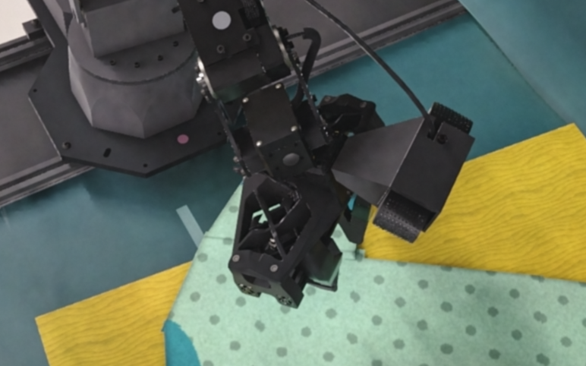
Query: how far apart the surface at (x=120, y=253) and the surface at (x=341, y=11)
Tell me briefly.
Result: Around 391 millimetres.
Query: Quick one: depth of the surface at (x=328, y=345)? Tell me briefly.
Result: 707 millimetres or so.
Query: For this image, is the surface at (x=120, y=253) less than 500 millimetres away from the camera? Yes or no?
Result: No
